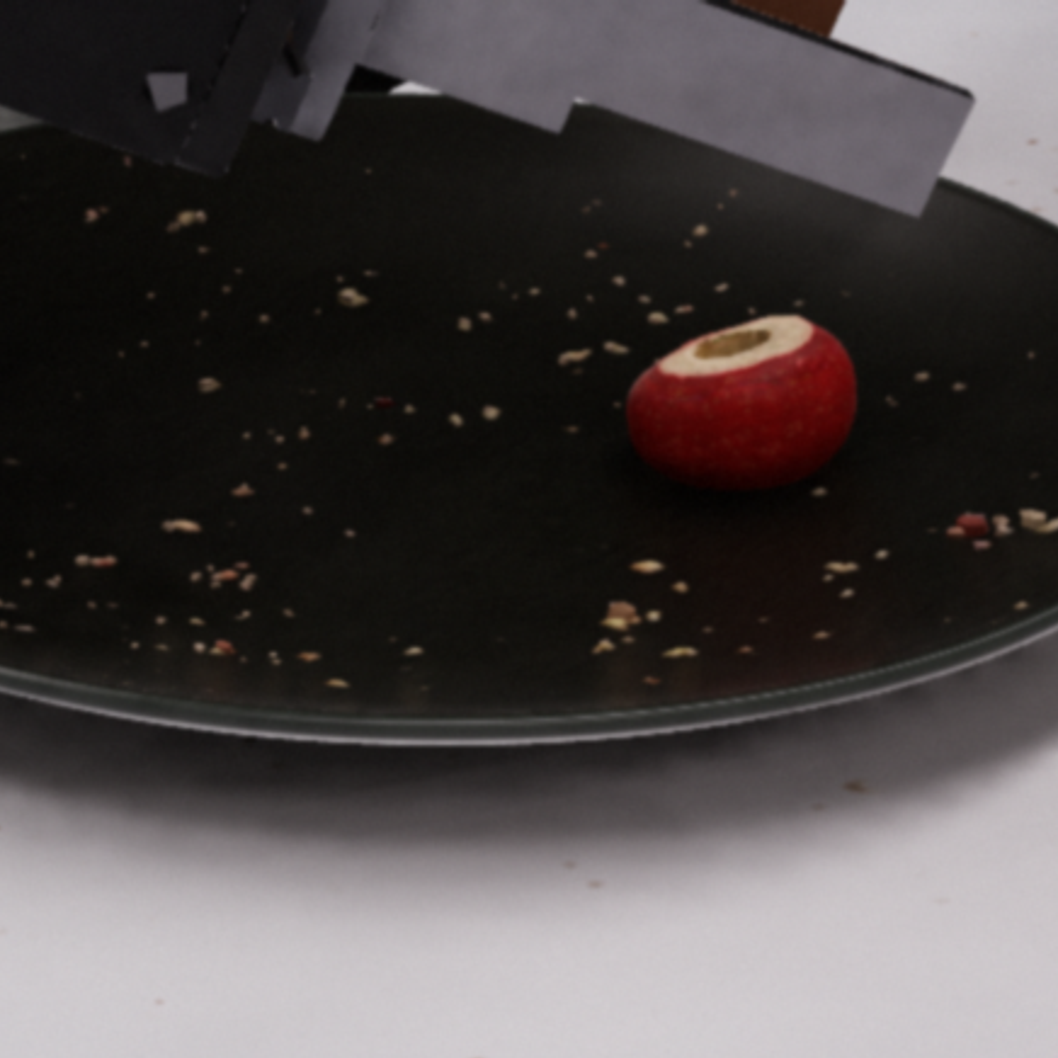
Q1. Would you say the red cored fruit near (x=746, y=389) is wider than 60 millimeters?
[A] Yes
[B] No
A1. [B] No

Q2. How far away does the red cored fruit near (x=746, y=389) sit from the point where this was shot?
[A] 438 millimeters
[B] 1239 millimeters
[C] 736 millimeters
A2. [C] 736 millimeters

